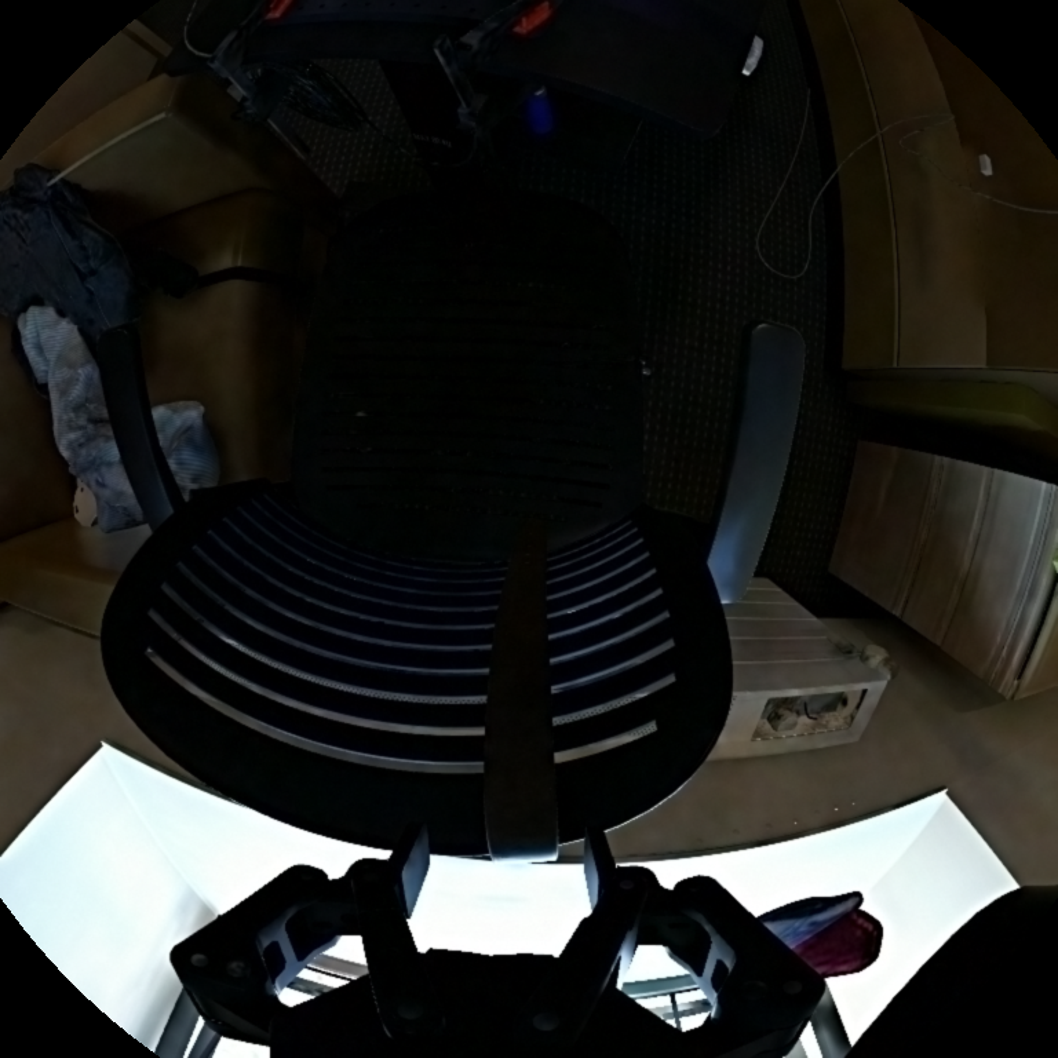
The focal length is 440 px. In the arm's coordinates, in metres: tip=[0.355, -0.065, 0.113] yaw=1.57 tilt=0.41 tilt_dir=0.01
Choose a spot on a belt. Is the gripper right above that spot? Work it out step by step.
Belt: pixel (520, 802)
Going straight down, the gripper lands at: (513, 680)
Offset right in the image ≈ 0.005 m
Offset up in the image ≈ -0.033 m
Image right, in the arm's axes = (cos(yaw), sin(yaw)) = (cos(1.57), sin(1.57)) = (0.001, 1.000)
Image up, in the arm's axes = (-sin(yaw), cos(yaw)) = (-1.000, 0.001)
Move = offset right · image right + offset up · image up = 0.005 · (0.001, 1.000) + (-0.033) · (-1.000, 0.001) = (0.033, 0.005) m
Target = tip + move = (0.355, -0.065) + (0.033, 0.005) = (0.388, -0.060) m
Length of the move = √(0.033² + 0.005²) = 0.033 m
Lined up (within 0.02 m)? 0.033 ≥ 0.02, so no
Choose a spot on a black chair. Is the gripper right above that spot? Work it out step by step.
Black chair: pixel (655, 544)
Going straight down, the gripper lands at: (513, 680)
Offset right in the image ≈ 0.114 m
Offset up in the image ≈ 0.045 m
Image right, in the arm's axes = (cos(yaw), sin(yaw)) = (cos(1.57), sin(1.57)) = (0.001, 1.000)
Image up, in the arm's axes = (-sin(yaw), cos(yaw)) = (-1.000, 0.001)
Move = offset right · image right + offset up · image up = 0.114 · (0.001, 1.000) + 0.045 · (-1.000, 0.001) = (-0.045, 0.114) m
Target = tip + move = (0.355, -0.065) + (-0.045, 0.114) = (0.310, 0.049) m
Length of the move = √((-0.045)² + 0.114²) = 0.123 m
Lined up (within 0.02 m)? 0.123 ≥ 0.02, so no
